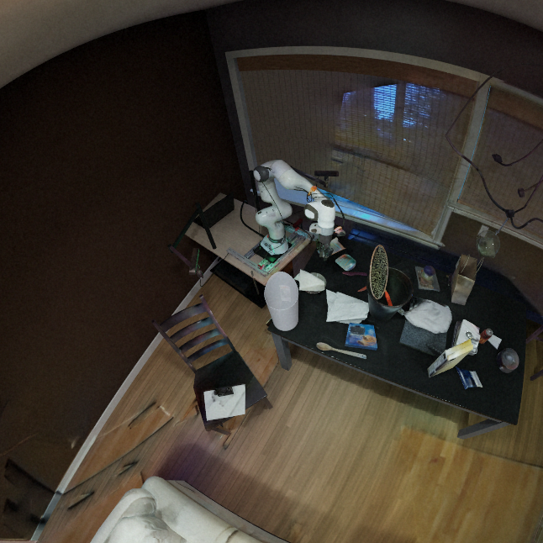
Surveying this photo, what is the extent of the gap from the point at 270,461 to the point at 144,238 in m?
2.035

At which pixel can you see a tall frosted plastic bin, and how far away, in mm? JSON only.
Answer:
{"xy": [276, 299], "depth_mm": 1747}

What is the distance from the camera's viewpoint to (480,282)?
2.315 meters

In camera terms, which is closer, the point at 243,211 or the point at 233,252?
the point at 233,252

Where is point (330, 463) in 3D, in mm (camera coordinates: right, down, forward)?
(448, 1457, 1774)

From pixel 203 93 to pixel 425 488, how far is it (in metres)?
3.717

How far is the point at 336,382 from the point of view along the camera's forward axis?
7.182ft

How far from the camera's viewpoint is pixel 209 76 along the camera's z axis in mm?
2052

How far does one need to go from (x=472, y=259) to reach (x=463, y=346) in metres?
0.703

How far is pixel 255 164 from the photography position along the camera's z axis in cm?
283.7

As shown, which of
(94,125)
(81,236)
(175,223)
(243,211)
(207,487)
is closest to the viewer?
(94,125)

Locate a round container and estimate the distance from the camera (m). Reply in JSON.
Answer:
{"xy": [509, 364], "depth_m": 1.265}

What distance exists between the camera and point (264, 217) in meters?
1.814

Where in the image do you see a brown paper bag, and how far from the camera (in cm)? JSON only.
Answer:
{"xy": [462, 282], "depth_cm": 151.3}

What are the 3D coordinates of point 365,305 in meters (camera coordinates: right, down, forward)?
(0.584, 0.209, 1.690)

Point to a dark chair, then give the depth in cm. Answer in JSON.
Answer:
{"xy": [219, 372], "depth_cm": 192.1}

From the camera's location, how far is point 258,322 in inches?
104.72

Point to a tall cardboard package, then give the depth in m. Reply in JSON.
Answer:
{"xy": [465, 347], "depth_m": 1.180}

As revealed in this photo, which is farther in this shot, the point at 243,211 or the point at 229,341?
the point at 243,211

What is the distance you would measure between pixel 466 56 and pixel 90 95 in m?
2.341

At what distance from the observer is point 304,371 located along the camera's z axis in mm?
2296

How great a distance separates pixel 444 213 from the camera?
6.771ft
